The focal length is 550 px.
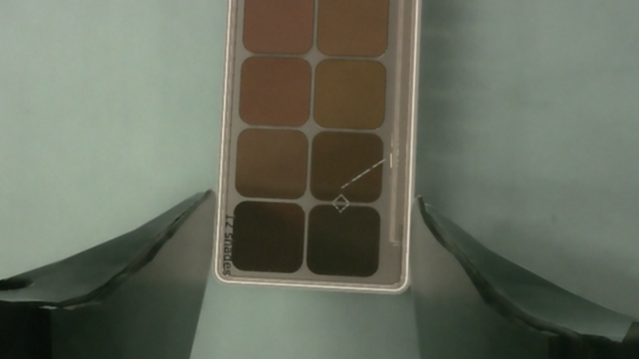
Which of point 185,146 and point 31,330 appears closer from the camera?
point 31,330

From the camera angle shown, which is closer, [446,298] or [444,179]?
[446,298]

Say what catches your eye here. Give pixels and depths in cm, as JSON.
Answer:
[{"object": "brown eyeshadow palette", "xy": [284, 199], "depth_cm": 14.5}]

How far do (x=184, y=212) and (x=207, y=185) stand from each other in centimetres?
5.5

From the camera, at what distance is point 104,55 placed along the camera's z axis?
0.177 meters

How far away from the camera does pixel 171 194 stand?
0.175m

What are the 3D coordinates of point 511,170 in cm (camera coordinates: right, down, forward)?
(6.2, -0.3, 18.0)

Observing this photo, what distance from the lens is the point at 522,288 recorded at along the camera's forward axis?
3.44 inches

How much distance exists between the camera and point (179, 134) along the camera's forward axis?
17.6 centimetres

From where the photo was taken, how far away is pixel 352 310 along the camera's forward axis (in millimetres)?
175

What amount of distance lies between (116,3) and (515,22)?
0.130m

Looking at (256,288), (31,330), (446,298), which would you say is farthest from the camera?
(256,288)

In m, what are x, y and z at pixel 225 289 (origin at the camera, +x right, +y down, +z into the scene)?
(-0.030, 0.035, 0.174)

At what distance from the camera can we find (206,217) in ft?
0.445

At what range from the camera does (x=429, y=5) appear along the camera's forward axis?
182mm

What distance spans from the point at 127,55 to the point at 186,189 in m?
0.048

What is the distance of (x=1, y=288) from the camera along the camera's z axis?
0.250ft

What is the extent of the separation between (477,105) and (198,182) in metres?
0.093
